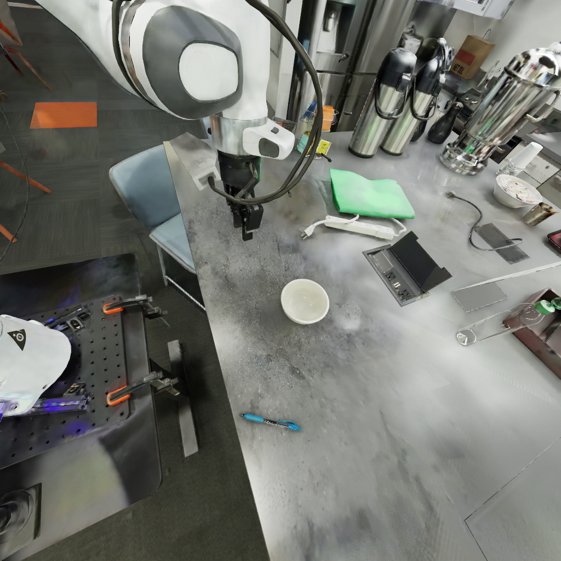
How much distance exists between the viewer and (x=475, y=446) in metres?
0.54

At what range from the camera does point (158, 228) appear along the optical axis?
1.20 metres

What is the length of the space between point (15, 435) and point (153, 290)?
1.32 m

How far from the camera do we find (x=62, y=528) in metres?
0.39

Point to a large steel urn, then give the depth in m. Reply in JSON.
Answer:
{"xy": [527, 97], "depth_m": 0.928}

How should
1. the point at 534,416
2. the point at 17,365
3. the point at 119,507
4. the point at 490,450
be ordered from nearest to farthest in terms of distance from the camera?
the point at 17,365, the point at 119,507, the point at 490,450, the point at 534,416

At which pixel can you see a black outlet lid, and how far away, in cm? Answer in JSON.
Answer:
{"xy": [432, 278], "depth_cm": 74.1}

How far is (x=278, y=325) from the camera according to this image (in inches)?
24.59

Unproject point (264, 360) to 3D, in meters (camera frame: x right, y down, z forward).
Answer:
(-0.039, 0.202, 0.571)

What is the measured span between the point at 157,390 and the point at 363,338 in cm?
54.8

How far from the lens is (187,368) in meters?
1.42

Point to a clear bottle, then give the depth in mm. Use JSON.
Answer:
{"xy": [494, 330], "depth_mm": 576}

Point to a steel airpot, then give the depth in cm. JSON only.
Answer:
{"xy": [366, 143], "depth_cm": 109.1}

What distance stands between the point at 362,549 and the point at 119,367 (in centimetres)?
60.4

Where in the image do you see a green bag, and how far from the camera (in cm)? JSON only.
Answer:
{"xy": [362, 190], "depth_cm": 94.8}

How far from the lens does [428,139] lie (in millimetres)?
1363

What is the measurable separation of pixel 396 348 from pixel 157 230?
3.956 ft

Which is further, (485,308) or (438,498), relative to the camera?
(485,308)

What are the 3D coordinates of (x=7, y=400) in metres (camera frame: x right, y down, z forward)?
(-0.500, 0.220, 0.416)

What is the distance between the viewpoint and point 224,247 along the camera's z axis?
74.0 centimetres

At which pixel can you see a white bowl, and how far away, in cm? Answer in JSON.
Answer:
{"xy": [304, 306], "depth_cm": 66.0}

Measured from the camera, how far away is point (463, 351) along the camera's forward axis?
2.168 ft

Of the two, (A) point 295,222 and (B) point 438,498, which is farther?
(A) point 295,222
